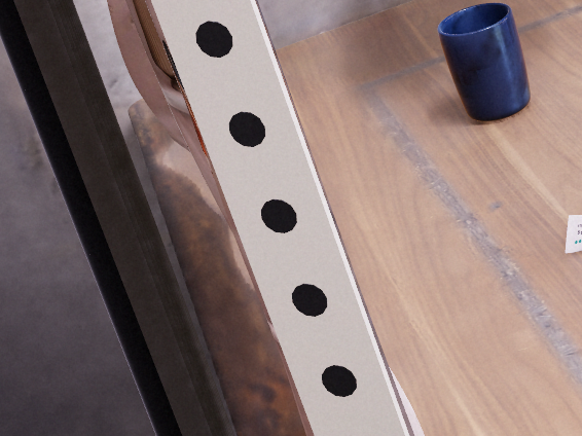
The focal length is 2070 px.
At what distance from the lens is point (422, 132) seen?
219.2 centimetres

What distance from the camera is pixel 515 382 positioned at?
5.495 ft

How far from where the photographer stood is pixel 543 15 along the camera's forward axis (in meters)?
2.39

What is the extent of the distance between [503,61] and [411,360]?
0.47 m

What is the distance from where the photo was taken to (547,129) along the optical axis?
2.10m

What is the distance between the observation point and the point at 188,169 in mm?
2299

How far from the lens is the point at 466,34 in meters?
2.11

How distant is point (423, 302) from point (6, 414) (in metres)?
0.99

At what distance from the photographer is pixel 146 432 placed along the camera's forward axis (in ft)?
8.95

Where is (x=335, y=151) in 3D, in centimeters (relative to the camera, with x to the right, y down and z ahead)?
(4.8, -7.1, 221.6)

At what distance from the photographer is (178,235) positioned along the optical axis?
7.032 feet

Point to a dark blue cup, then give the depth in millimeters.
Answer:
(487,31), 2106 millimeters

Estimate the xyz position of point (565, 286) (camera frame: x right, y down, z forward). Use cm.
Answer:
(23.9, 6.0, 179.2)
